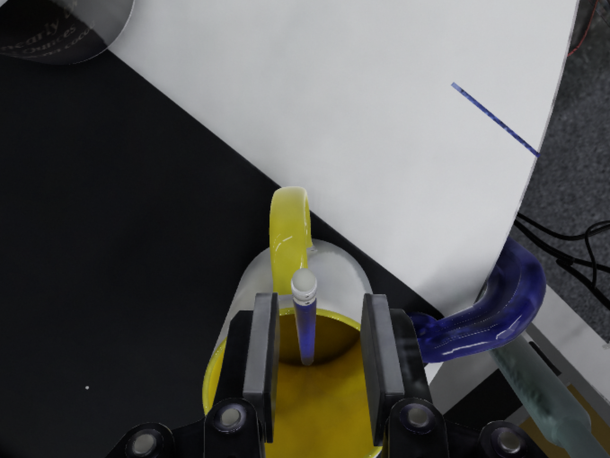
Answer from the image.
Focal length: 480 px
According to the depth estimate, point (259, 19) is 249 millimeters from the camera.
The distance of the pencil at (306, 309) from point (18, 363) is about 250 millimeters.
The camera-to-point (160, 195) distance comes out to 273 millimeters.
